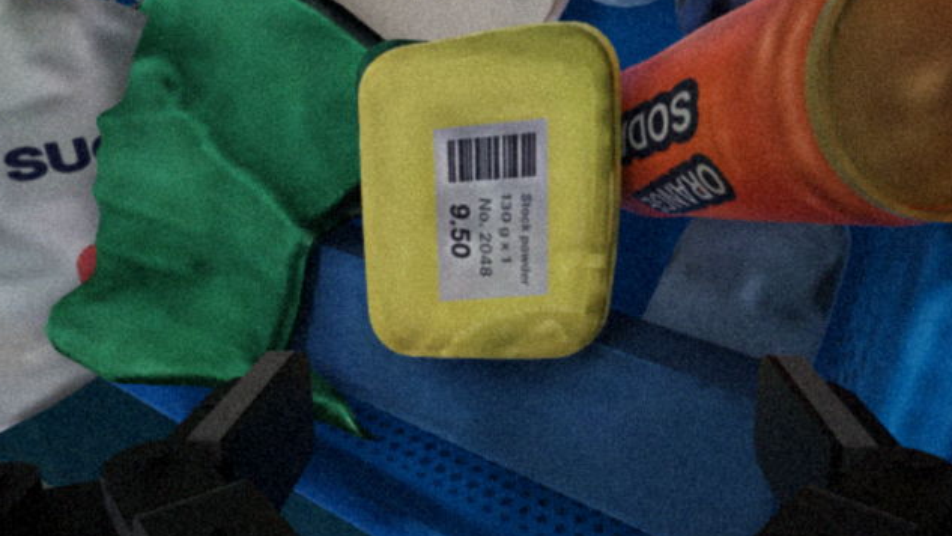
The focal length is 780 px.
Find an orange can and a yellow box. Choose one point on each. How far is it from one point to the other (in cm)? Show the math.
Orange can: at (868, 130), depth ≈ 13.7 cm
Yellow box: at (524, 199), depth ≈ 21.6 cm
Difference in the image plane ≈ 6.2 cm
Depth difference = 21.6 − 13.7 = 7.9 cm
Total distance = √(difference in the image plane² + depth difference²) = √(6.2² + 7.9²) = 10.0 cm
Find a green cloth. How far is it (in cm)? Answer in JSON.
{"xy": [205, 259], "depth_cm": 29.2}
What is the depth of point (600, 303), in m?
0.217
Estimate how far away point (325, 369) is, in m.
0.288
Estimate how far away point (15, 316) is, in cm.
29.8
